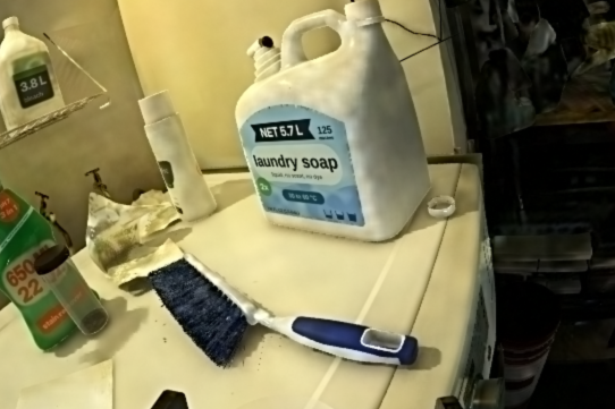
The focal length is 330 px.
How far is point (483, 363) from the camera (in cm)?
26.0
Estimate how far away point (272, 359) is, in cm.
24.4
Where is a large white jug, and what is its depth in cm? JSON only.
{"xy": [340, 127], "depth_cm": 32.4}
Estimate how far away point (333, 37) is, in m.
0.62
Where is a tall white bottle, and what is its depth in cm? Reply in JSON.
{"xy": [171, 146], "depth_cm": 51.4}
